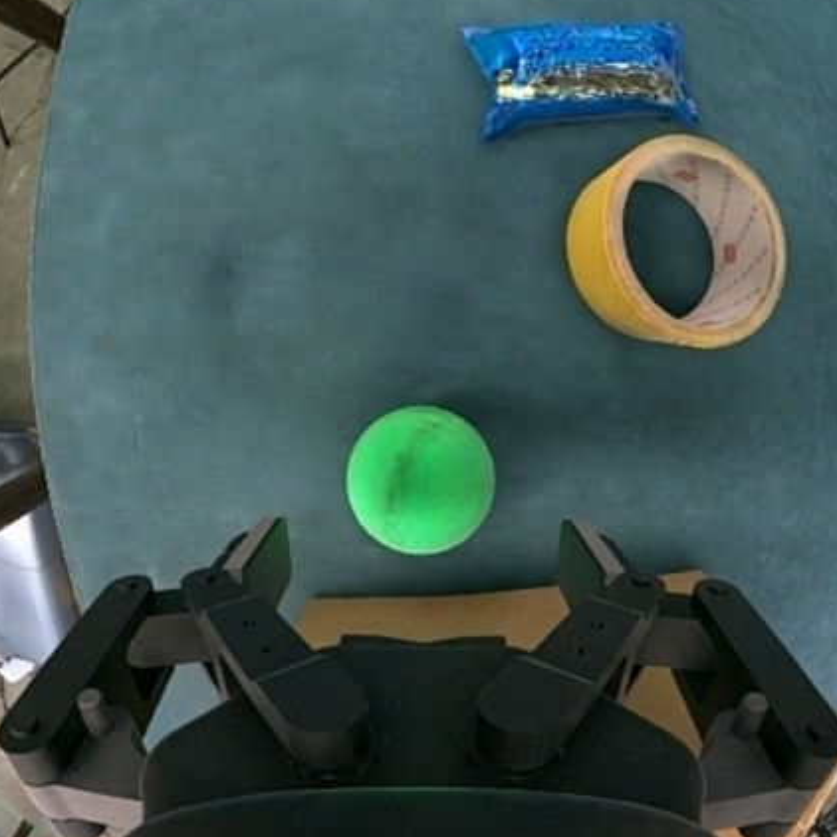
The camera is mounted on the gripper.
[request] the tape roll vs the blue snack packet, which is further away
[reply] the tape roll
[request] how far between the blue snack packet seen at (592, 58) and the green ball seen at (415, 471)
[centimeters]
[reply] 19.4 cm
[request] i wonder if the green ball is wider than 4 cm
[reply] yes
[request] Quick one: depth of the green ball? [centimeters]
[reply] 18.6 cm
